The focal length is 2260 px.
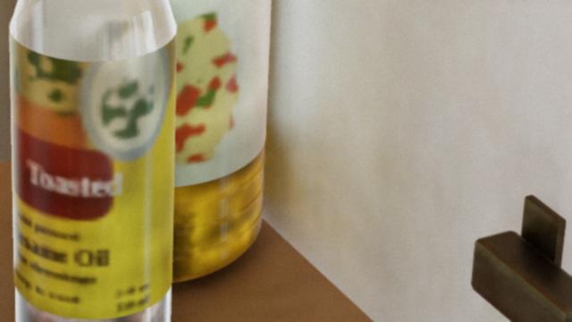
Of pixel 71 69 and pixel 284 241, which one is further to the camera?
pixel 284 241

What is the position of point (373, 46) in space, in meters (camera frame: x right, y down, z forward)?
(0.029, -0.038, 0.745)

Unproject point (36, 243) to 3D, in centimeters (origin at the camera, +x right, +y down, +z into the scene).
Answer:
(-7.9, 2.6, 71.3)

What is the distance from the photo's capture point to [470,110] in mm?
699

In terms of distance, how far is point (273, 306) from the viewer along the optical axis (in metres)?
0.789

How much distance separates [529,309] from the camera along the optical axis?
65.9 cm

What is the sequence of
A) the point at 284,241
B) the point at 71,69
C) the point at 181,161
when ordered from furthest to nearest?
the point at 284,241, the point at 181,161, the point at 71,69

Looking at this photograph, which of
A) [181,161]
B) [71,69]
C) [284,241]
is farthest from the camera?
[284,241]

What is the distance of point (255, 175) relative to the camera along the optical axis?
79.8cm

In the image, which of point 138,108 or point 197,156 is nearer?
point 138,108

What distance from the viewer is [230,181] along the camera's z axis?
0.785 meters

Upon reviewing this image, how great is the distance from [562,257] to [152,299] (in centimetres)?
13.8

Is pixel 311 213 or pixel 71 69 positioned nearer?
pixel 71 69

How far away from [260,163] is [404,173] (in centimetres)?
7.6

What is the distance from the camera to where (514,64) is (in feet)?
2.207

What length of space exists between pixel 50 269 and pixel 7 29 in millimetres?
162

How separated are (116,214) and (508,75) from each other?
0.129 m

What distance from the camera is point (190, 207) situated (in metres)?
0.779

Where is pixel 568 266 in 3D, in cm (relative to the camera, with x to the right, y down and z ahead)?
(8.4, 3.1, 66.9)

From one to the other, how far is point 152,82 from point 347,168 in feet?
0.363

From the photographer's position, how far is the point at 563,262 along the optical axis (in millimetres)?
671

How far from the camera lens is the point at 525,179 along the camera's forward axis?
2.231ft

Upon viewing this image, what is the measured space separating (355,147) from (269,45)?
0.052 metres
